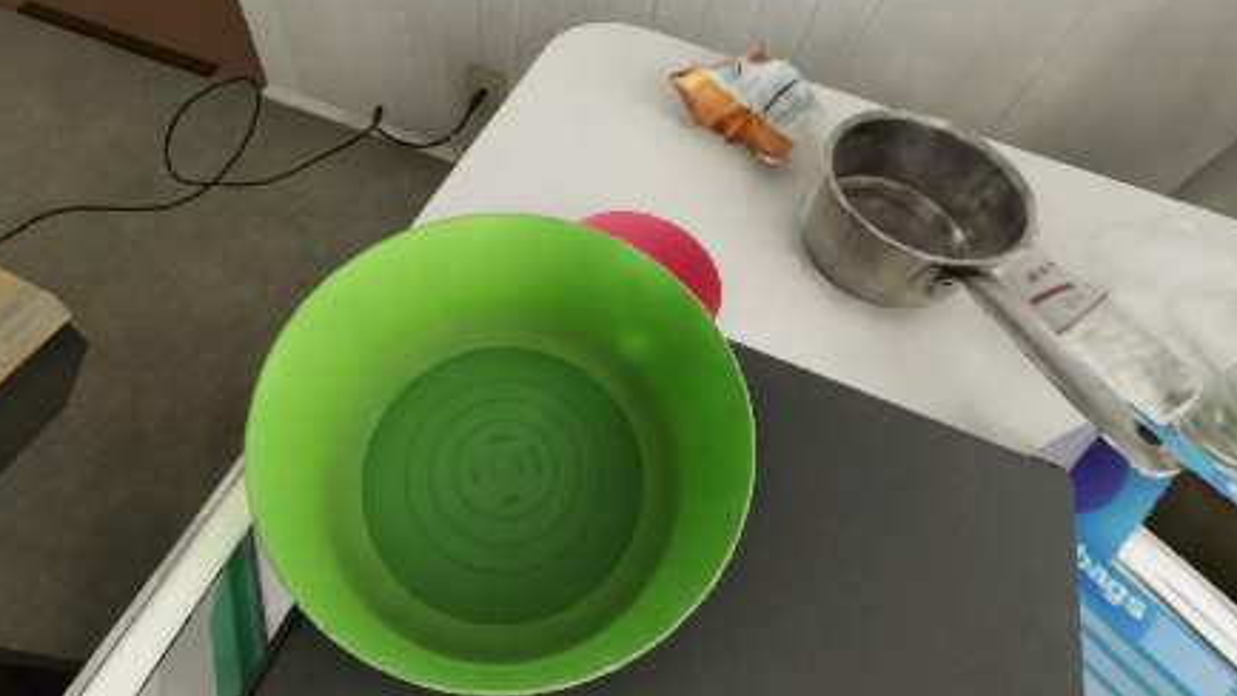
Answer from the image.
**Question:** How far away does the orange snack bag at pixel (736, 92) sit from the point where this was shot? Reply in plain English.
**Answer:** It's 565 mm away.

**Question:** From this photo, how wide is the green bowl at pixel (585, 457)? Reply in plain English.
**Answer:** Best guess: 120 mm.

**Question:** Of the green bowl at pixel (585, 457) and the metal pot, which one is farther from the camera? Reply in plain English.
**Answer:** The metal pot is the farther one.

